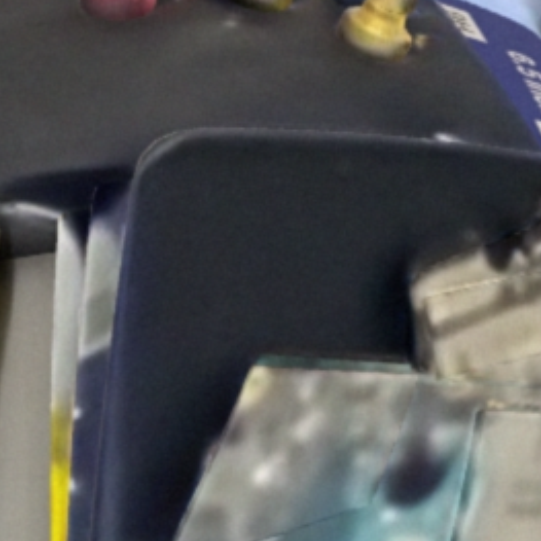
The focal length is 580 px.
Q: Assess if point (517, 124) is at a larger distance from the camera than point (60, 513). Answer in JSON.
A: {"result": true}
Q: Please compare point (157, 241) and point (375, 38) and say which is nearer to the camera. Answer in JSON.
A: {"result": "point (157, 241)"}
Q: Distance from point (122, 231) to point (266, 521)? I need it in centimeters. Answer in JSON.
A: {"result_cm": 4.9}
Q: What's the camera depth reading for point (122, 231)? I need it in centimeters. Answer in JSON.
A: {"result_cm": 8.8}
